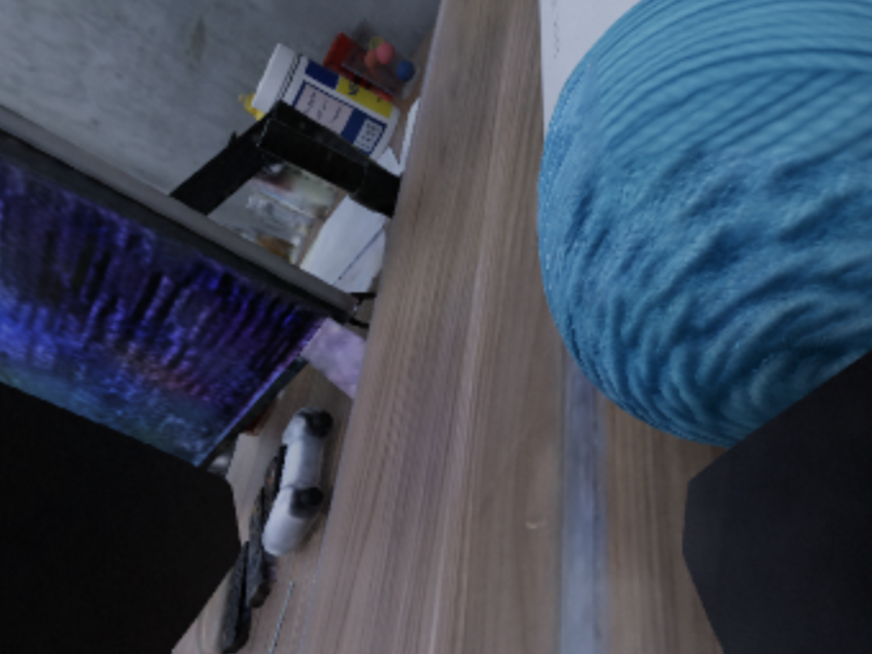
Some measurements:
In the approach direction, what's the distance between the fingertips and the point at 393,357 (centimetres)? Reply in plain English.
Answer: 34.4 centimetres from the fingertips.
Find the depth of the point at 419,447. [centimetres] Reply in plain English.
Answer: I'd say 35.5 centimetres.
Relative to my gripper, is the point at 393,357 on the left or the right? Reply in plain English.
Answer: Left!
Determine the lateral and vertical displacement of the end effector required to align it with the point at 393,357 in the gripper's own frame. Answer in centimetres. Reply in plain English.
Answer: You'd move 8.5 centimetres left and 9.7 centimetres down.
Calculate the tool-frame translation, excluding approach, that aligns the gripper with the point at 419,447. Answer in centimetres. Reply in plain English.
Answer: You'd move 5.2 centimetres left and 12.0 centimetres down.
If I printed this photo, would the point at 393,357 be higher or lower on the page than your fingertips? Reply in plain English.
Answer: The point at 393,357 is higher in the photo.
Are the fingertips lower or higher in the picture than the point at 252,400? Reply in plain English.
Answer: In the picture, the fingertips appear lower than the point at 252,400.
